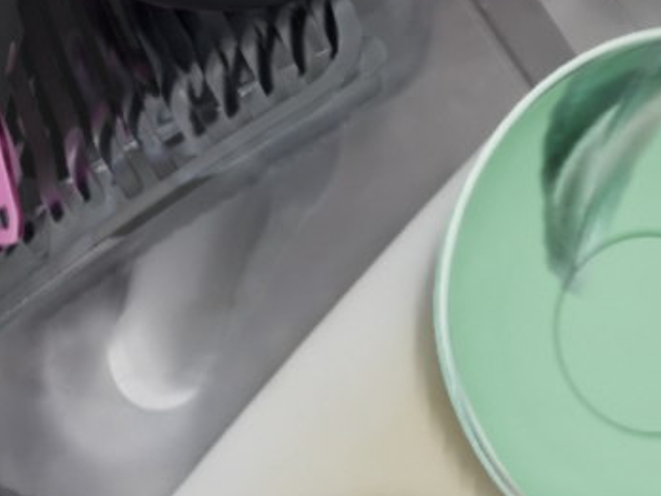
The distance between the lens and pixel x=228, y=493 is 0.282 m.
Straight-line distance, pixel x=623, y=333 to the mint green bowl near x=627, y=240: 0.037 m.
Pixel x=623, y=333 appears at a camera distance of 0.258 m.
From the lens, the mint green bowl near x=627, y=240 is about 0.262 m away.
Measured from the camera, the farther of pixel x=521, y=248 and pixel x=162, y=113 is pixel x=162, y=113.
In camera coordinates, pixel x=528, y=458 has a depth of 0.242 m.
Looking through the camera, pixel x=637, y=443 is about 0.250 m away.
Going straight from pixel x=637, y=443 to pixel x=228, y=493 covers 0.165 m.
